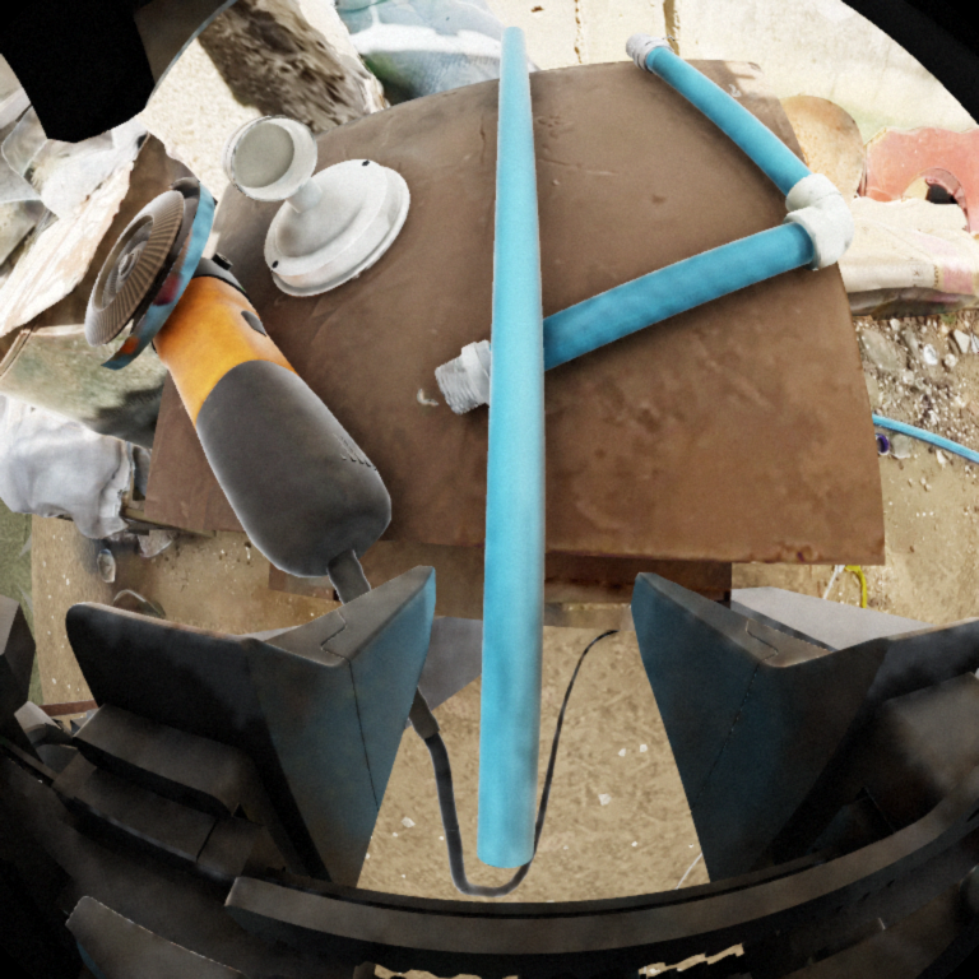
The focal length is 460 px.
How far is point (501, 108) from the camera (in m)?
0.209
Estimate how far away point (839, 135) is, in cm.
52.8
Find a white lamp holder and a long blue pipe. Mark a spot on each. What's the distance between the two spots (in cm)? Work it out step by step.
White lamp holder: at (319, 214), depth ≈ 23.1 cm
Long blue pipe: at (505, 685), depth ≈ 13.6 cm
Gap in the image plane ≈ 25.2 cm
Depth gap = 23.1 - 13.6 = 9.5 cm
Distance = sqrt(gap in the image plane^2 + depth gap^2) = sqrt(25.2^2 + 9.5^2) = 26.9 cm
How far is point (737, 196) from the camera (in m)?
0.189
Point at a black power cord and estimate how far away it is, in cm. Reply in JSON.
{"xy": [442, 757], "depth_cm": 17.1}
